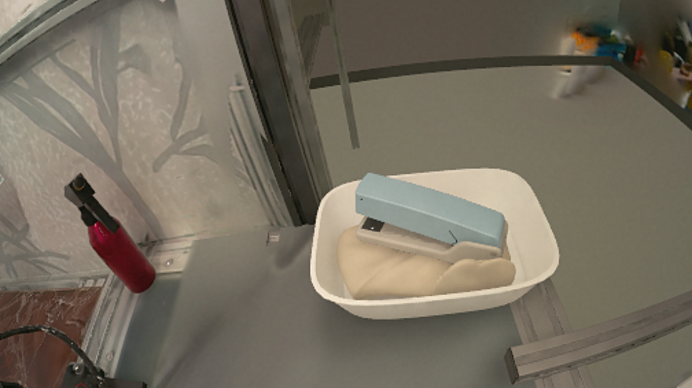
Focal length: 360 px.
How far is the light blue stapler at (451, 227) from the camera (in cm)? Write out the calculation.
Real size ≈ 14.1 cm
Opposite edges: (355, 204), (505, 241)
Size in pixels = √((505 − 355)² + (241 − 204)²) = 154 px
Distance = focal length × real size ÷ size in pixels = 360 × 14.1 ÷ 154 = 33.0 cm
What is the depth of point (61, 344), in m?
0.342
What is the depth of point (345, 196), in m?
0.417
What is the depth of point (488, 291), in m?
0.293
